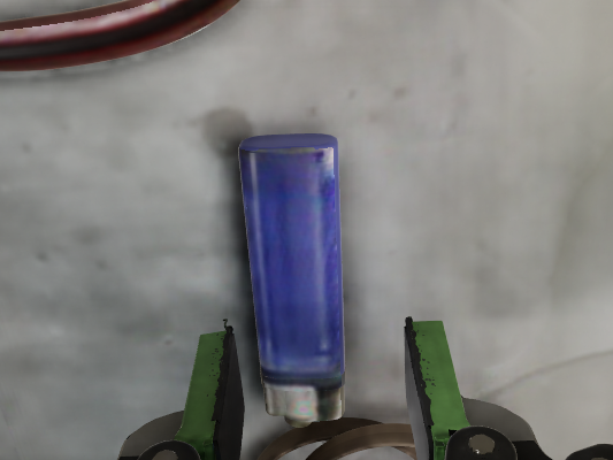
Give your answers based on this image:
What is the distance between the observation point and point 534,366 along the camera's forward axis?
190mm

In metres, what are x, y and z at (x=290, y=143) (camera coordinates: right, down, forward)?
(-0.004, -0.020, 0.151)

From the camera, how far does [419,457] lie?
14.0 centimetres

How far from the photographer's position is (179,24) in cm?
13.8

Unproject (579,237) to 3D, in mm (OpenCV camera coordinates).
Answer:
(71, 2, 172)

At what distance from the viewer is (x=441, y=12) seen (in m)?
0.15

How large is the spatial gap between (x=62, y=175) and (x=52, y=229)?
16 millimetres

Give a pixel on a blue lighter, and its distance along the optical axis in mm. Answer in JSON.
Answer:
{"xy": [314, 390], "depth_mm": 179}

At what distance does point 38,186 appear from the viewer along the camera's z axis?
165 mm

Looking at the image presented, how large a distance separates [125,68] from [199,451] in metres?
0.09

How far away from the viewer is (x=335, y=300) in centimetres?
16.7

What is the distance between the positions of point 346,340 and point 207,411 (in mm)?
66

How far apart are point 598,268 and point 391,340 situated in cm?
5.9

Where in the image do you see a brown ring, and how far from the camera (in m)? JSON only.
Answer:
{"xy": [336, 445], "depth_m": 0.187}

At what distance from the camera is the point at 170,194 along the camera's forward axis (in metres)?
0.17

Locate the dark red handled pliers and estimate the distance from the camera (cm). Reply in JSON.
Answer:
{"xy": [6, 43], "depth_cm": 14.0}

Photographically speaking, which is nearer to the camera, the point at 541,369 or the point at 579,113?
the point at 579,113

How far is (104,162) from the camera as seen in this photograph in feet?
0.53

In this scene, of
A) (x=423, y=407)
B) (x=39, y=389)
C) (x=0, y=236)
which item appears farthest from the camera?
(x=39, y=389)

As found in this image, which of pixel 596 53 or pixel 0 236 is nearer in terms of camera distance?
pixel 596 53
